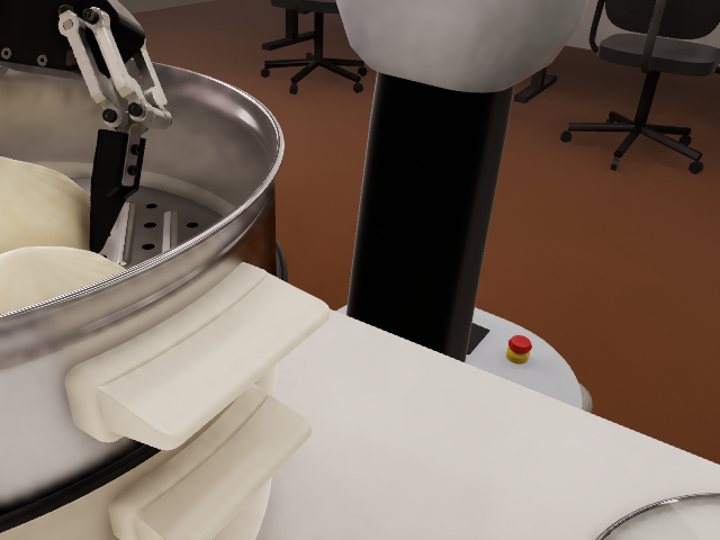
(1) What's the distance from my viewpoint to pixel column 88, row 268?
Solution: 256 mm
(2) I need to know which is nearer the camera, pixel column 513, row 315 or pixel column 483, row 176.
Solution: Pixel column 483, row 176
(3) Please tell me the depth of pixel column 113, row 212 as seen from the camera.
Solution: 323 mm
